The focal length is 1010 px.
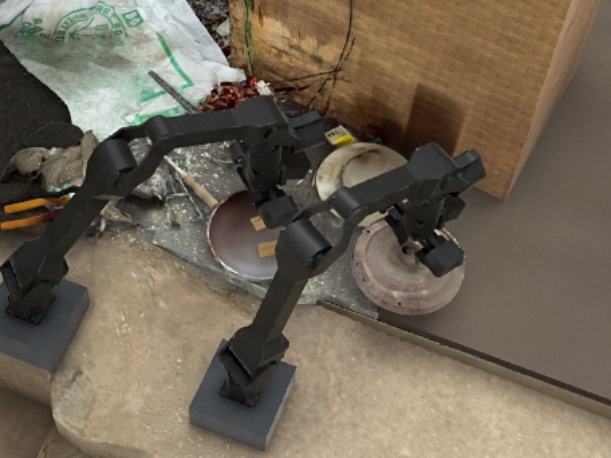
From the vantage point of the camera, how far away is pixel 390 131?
1.997 metres

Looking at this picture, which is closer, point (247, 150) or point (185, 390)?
point (247, 150)

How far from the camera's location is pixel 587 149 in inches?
81.41

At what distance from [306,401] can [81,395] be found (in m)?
0.397

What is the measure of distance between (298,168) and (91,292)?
44.8cm

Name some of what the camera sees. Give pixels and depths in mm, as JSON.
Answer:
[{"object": "striped cloth", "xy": [47, 174], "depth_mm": 1877}, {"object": "white sack", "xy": [111, 8], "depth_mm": 2111}]

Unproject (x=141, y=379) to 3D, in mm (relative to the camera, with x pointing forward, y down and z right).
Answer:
(1804, 269, -292)

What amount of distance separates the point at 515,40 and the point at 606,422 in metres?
0.703

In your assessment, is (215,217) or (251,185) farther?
(215,217)

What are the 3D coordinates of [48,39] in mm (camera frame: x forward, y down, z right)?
(2075, -387, -523)

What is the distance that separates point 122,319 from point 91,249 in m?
0.142

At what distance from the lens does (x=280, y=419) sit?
1.760 metres

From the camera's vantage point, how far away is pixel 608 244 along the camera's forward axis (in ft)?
6.363

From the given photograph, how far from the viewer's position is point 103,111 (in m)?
2.002

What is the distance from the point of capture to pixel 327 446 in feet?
5.705

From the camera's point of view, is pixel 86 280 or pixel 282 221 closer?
pixel 282 221

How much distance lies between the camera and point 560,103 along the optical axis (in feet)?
6.993

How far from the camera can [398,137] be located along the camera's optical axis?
199.6cm
